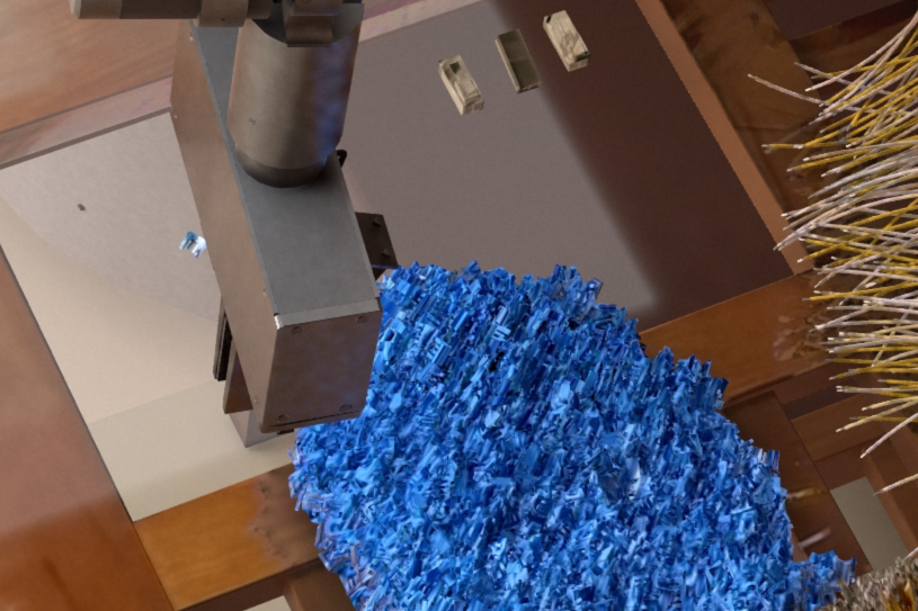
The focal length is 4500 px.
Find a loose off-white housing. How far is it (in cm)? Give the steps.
Pixel: (452, 73)
Edges: (446, 58), (475, 111)
Size in the image = √((475 - 446)² + (111 - 58)²) = 60 px
True size ≈ 2.9 cm
Distance from the camera = focal length × true size / size in the image = 4500 × 2.9 / 60 = 217.5 cm
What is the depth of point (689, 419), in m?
2.018
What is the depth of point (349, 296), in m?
1.784
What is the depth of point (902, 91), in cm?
212.4
